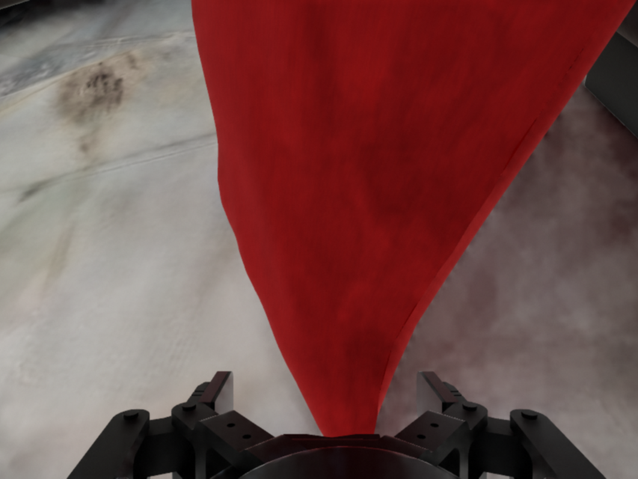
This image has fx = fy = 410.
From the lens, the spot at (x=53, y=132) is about 0.52 meters away.
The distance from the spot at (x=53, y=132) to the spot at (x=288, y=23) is 0.53 meters.
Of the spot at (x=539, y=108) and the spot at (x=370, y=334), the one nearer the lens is the spot at (x=539, y=108).
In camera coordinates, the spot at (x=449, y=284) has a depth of 0.28 meters.
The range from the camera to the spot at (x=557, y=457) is 0.12 meters.
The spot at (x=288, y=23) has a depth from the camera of 0.11 meters.
